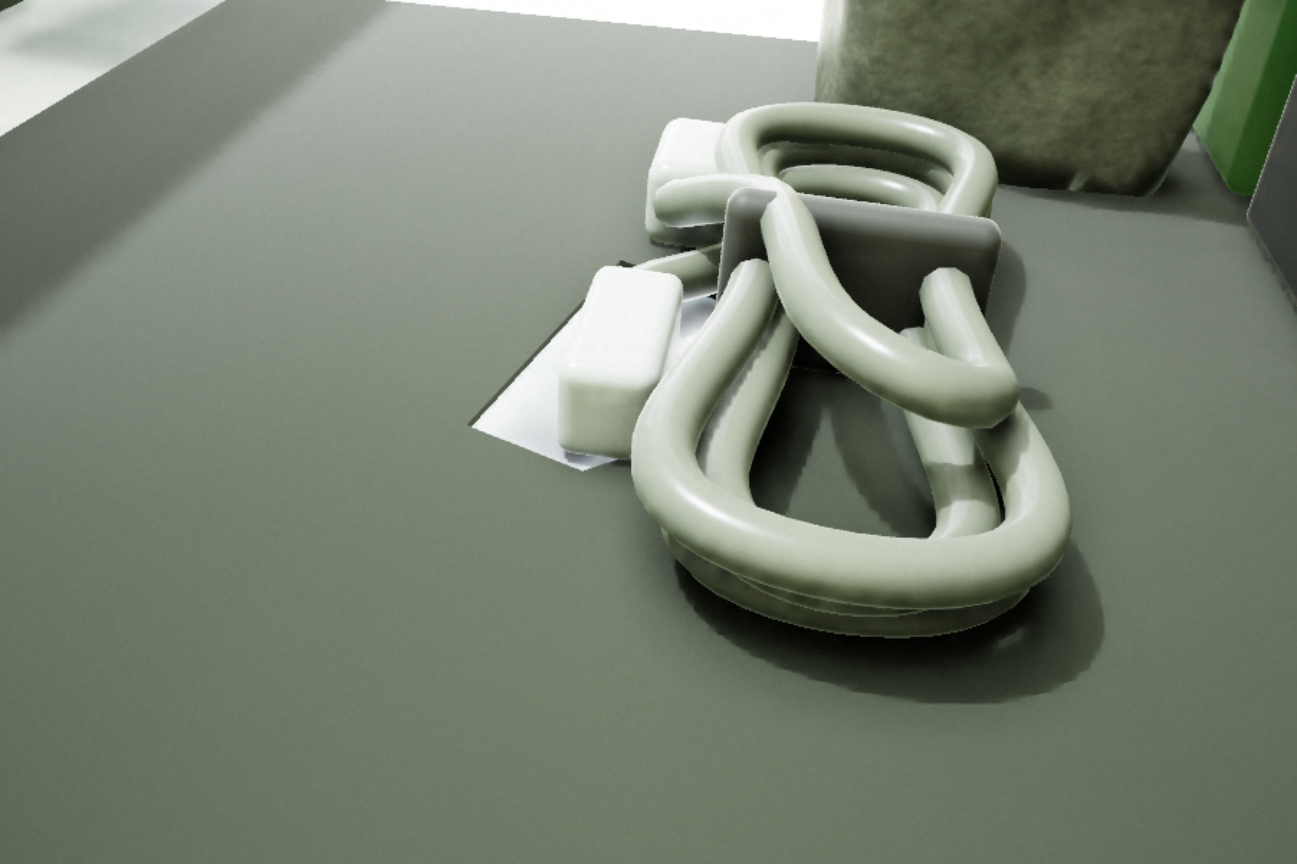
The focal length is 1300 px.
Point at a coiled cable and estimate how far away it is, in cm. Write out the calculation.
Pixel: (860, 260)
Opposite edges: (556, 433), (993, 335)
Size in the image = √((993 - 556)² + (433 - 335)²) = 448 px
Physical size ≈ 4.9 cm
Depth = focal length · physical size / size in the image = 1300 · 4.9 / 448 = 14.2 cm
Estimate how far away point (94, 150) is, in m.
0.197
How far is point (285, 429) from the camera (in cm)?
14.3
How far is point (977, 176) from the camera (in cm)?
18.0
